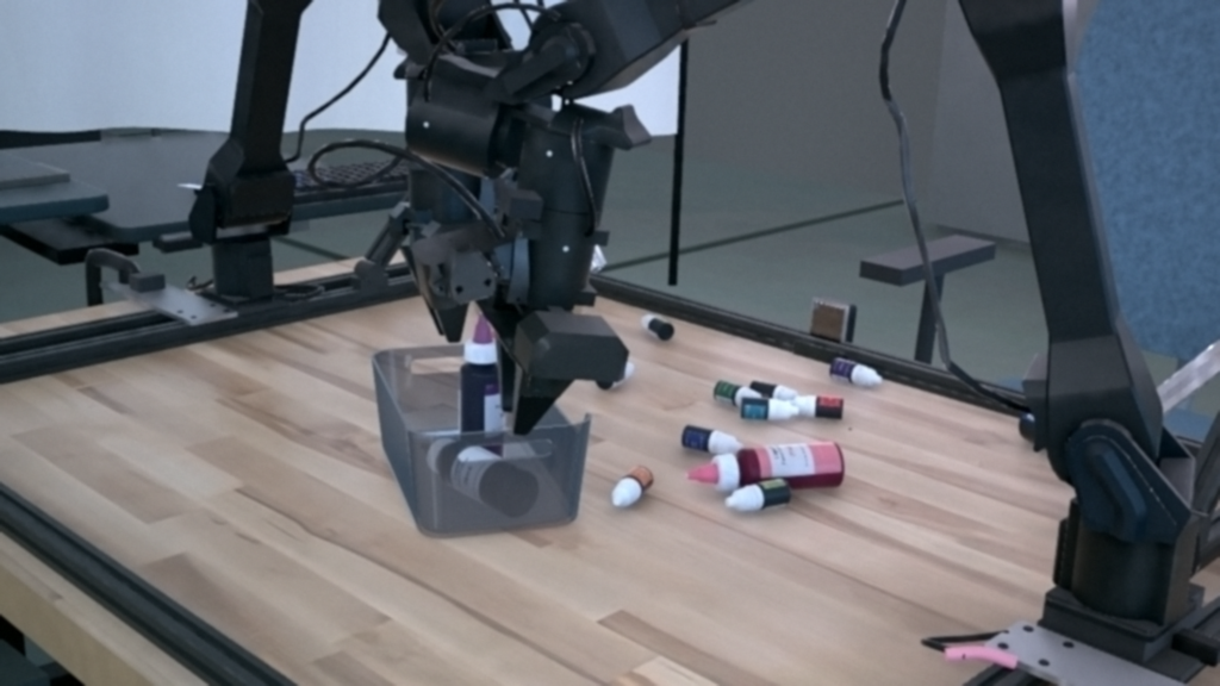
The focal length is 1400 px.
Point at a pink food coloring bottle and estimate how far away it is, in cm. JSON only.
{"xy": [813, 463], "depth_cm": 104.1}
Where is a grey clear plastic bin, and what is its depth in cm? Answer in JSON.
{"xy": [409, 446], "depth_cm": 93.7}
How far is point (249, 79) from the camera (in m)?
1.285
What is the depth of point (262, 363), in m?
1.304
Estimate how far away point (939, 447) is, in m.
1.155
